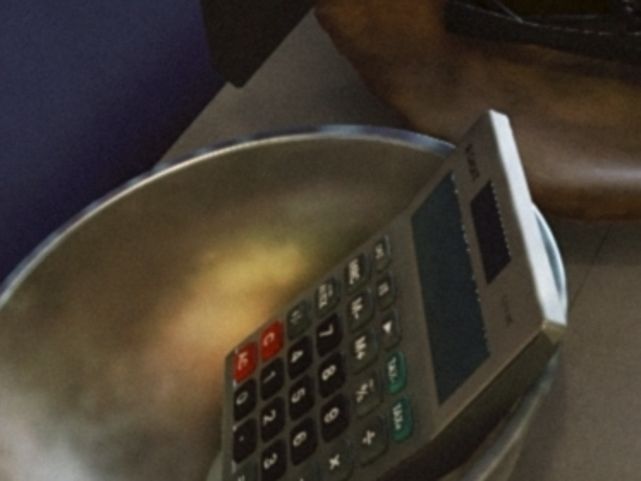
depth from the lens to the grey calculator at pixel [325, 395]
The camera is 39.0 centimeters from the grey calculator at pixel [325, 395].
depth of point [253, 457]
The camera is 40.4 centimeters from point [253, 457].
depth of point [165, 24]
The camera is 62.4 centimeters from point [165, 24].
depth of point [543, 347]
The camera is 31.8 centimeters from point [543, 347].
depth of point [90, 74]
The camera is 58.1 centimeters from point [90, 74].
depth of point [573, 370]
The camera is 43.3 centimeters from point [573, 370].
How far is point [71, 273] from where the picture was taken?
Roughly 44.2 centimeters.
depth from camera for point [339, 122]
57.7 centimeters from the camera.
